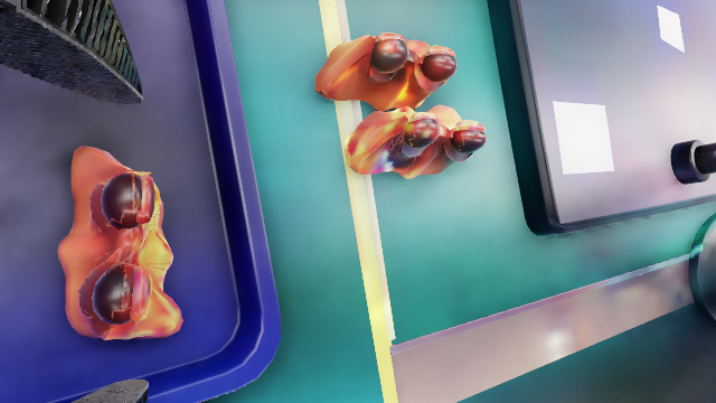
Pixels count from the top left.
Please report the distance between the lens and point (324,152).
A. 276 mm B. 88 mm C. 156 mm D. 491 mm
A

Please report the distance between the lens and point (704,268).
A. 1129 mm B. 1763 mm C. 723 mm D. 463 mm
D

Please report the distance between the lens and point (90,346).
A. 97 mm B. 423 mm C. 202 mm
C

